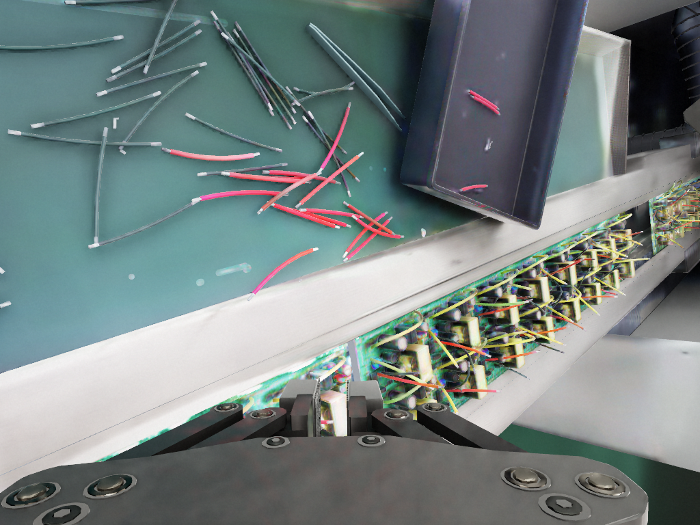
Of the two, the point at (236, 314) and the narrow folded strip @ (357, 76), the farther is the narrow folded strip @ (357, 76).
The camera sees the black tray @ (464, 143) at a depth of 0.340 m.
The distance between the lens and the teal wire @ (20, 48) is 0.169 m.
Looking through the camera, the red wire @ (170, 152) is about 0.206 m away.
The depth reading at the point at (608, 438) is 1.012 m.
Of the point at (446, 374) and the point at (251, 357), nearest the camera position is the point at (251, 357).
